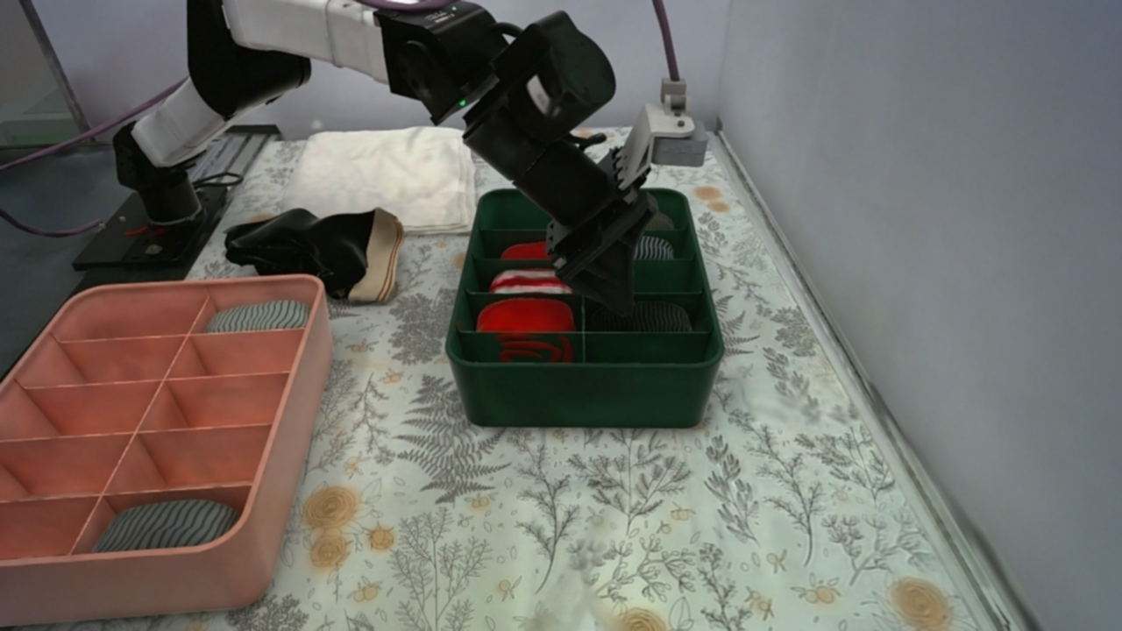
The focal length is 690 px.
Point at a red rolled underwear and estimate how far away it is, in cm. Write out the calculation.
Position in the image: (549, 320)
Endpoints: (479, 315), (572, 315)
Apparent size = 572 - 479 = 93 px
Real size ~ 9.0 cm
Depth = focal length * real size / apparent size = 690 * 9.0 / 93 = 66.8 cm
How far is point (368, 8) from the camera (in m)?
0.519
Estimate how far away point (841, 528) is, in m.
0.545
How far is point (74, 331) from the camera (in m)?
0.653
